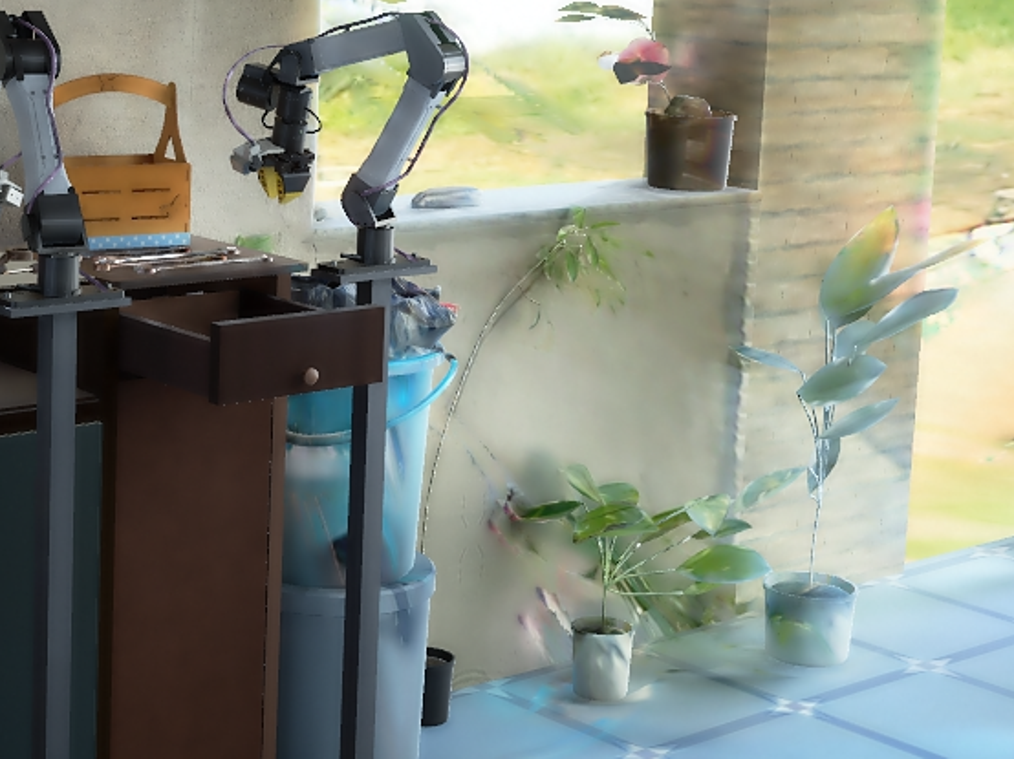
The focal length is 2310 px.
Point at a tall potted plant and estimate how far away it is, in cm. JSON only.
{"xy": [745, 498], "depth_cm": 499.3}
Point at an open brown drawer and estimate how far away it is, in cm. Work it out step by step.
Location: (191, 357)
Edge pixels: (119, 357), (384, 331)
Span in pixels = √((384 - 119)² + (357 - 331)²) = 266 px
Actual span ≈ 42.5 cm
Distance = focal length × actual span / span in pixels = 2310 × 42.5 / 266 = 369.1 cm
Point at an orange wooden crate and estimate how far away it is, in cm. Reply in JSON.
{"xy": [163, 216], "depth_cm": 407.3}
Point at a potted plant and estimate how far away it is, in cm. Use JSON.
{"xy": [612, 644], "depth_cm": 478.5}
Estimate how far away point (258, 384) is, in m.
3.54
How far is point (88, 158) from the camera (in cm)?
404.0
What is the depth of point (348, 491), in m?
4.04
